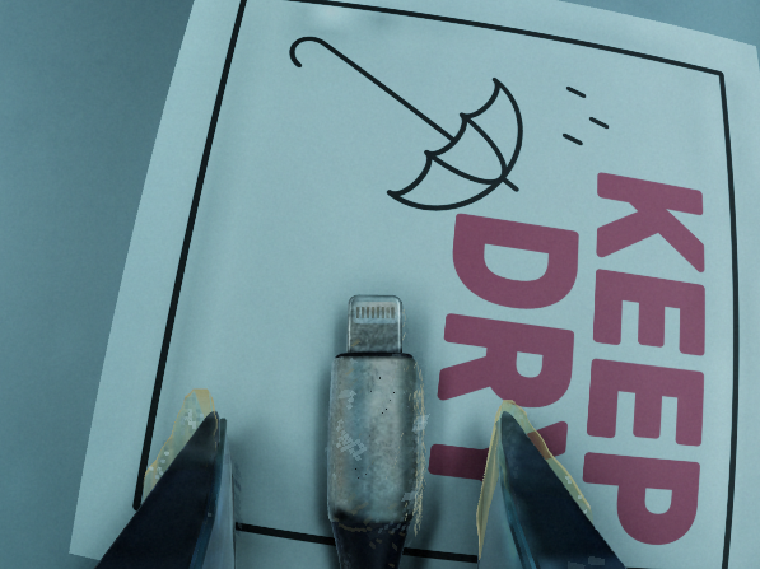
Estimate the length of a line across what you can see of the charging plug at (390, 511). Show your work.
True span ≈ 1.1 cm
Edge pixels: (328, 511), (427, 511)
Span in pixels = 427 − 328 = 99 px
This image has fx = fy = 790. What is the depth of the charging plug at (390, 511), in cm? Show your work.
Depth = focal length × true span / span in pixels = 790 × 1.1 / 99 = 8.8 cm
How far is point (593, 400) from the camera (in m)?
0.096
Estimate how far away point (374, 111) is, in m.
0.108
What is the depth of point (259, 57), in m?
0.110
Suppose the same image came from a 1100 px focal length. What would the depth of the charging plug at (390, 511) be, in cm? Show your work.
Depth = focal length × true span / span in pixels = 1100 × 1.1 / 99 = 12.2 cm
